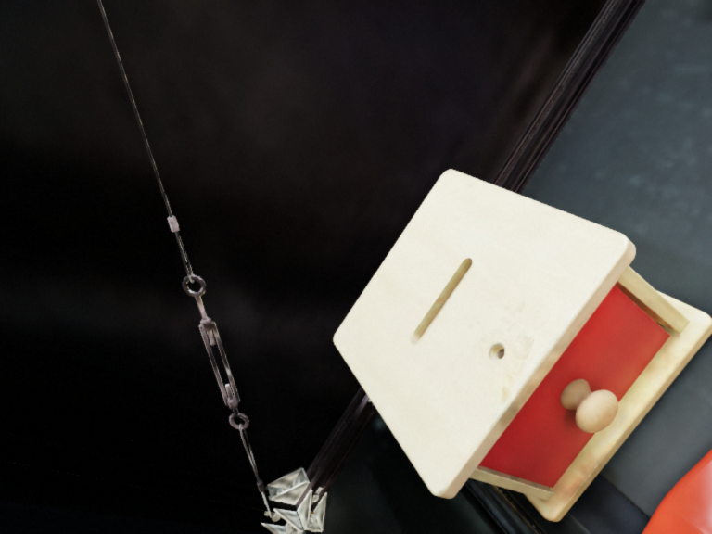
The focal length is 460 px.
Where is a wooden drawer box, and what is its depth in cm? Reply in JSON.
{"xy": [489, 300], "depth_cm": 24.5}
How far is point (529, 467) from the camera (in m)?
0.258
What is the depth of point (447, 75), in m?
0.370
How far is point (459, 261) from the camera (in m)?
0.275
